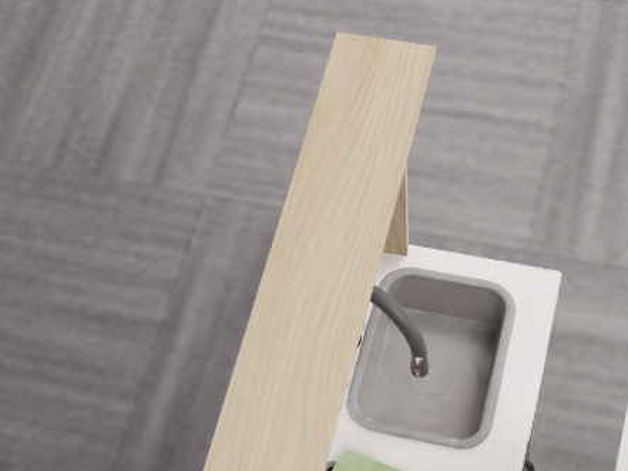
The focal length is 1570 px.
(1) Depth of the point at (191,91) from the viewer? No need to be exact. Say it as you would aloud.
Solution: ten feet
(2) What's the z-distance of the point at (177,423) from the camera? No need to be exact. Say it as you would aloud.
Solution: nine feet
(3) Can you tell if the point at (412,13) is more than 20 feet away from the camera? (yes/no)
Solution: no
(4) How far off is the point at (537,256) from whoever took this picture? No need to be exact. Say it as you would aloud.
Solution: nine feet
